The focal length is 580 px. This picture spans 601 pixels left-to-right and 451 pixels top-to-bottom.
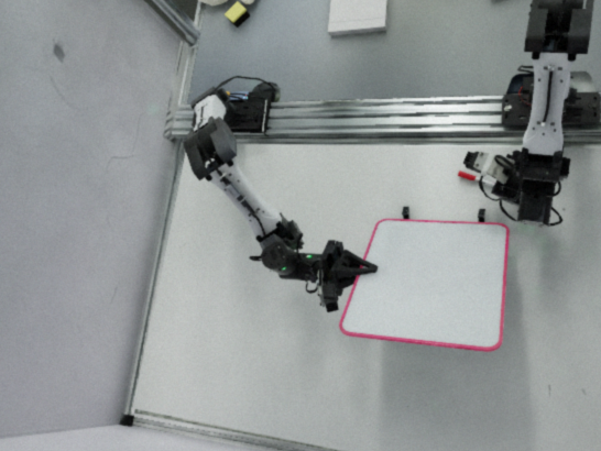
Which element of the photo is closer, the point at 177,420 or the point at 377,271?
the point at 377,271

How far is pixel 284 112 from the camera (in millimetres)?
1500

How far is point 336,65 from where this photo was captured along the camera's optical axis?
147.9 cm

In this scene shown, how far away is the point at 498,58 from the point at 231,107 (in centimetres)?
67.0

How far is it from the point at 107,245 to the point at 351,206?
1.950 ft

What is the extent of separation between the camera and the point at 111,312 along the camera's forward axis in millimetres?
1429

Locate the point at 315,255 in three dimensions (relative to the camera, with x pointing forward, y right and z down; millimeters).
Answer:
(1188, 31, 61)

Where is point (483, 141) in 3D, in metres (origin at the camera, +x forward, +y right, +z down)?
(1.330, 0.428, -0.197)

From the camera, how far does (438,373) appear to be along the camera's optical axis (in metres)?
1.232

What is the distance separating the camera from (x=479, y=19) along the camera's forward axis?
137.2 centimetres

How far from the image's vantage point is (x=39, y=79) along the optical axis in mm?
1184

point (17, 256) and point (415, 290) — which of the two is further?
point (17, 256)

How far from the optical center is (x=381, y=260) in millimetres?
1175

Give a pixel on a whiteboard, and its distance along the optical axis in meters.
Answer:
(433,266), 1.129 meters

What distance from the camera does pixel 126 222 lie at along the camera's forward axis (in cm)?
146.4

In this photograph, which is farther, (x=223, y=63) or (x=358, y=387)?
(x=223, y=63)

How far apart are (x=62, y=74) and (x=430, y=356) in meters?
0.998

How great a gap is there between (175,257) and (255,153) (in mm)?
345
